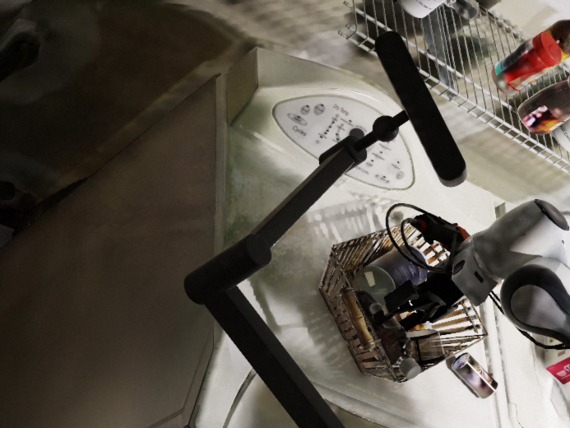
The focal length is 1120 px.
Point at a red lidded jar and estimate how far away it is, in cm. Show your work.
Location: (508, 74)
Endpoints: (495, 84), (537, 55)
Apparent span = √((537 − 495)² + (84 − 55)²) = 51 px
Physical span ≈ 9.7 cm
Depth = focal length × physical span / apparent span = 1120 × 9.7 / 51 = 213.0 cm
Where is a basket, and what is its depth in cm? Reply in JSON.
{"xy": [359, 321], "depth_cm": 177.3}
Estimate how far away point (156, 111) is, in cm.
245.5
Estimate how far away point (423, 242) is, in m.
2.12
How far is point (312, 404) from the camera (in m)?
1.02
